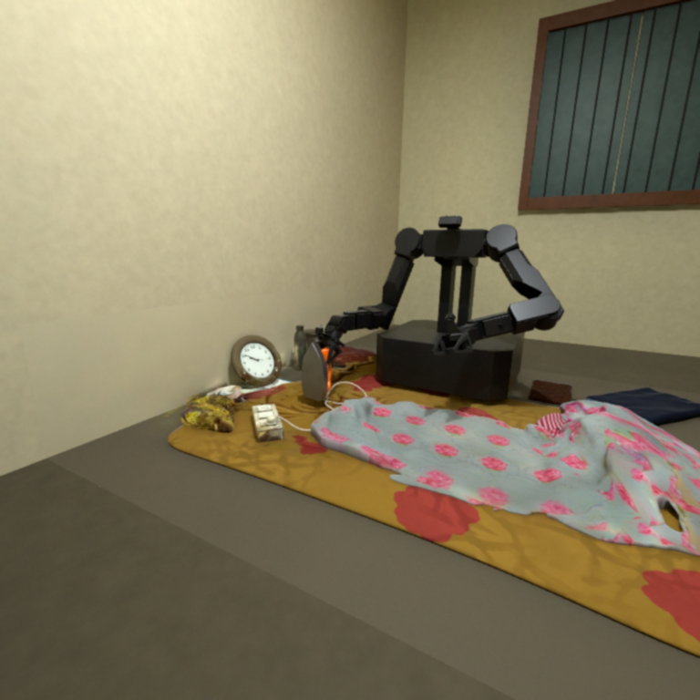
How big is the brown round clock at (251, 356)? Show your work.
Physical size ≈ 25.2 cm
Edges: (236, 341), (275, 380)
Size in pixels = √((275 - 236)² + (380 - 341)²) = 55 px
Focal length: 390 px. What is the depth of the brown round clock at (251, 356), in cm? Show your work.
Distance = focal length × physical size / size in pixels = 390 × 25.2 / 55 = 178.7 cm
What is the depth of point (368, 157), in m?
2.655
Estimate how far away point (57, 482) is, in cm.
104.2
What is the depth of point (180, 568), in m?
0.767
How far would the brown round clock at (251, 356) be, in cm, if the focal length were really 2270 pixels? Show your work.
Distance = focal length × physical size / size in pixels = 2270 × 25.2 / 55 = 1040.1 cm
